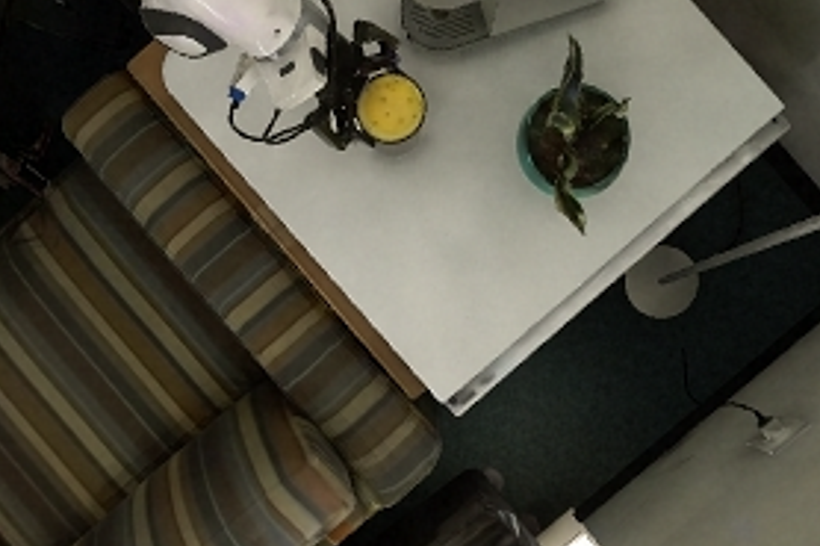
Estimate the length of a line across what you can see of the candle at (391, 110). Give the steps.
Real size: about 9.9 cm
Edge pixels: (370, 80), (416, 144)
Size in the image = sqrt((416 - 370)^2 + (144 - 80)^2) = 79 px
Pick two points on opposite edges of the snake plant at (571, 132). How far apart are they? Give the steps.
Real size: about 13.7 cm
Edge pixels: (528, 109), (626, 162)
Size in the image = sqrt((626 - 528)^2 + (162 - 109)^2) = 111 px
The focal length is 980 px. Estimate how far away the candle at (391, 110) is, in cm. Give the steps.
Depth = focal length * real size / size in the image = 980 * 9.9 / 79 = 122.8 cm
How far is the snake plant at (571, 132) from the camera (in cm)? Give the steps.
Depth = focal length * real size / size in the image = 980 * 13.7 / 111 = 121.0 cm
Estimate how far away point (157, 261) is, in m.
1.577
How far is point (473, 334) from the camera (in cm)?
131.8
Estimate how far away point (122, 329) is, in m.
1.581
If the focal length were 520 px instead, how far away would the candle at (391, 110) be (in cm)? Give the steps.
Depth = focal length * real size / size in the image = 520 * 9.9 / 79 = 65.2 cm
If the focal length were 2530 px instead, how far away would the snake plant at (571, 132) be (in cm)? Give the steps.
Depth = focal length * real size / size in the image = 2530 * 13.7 / 111 = 312.3 cm
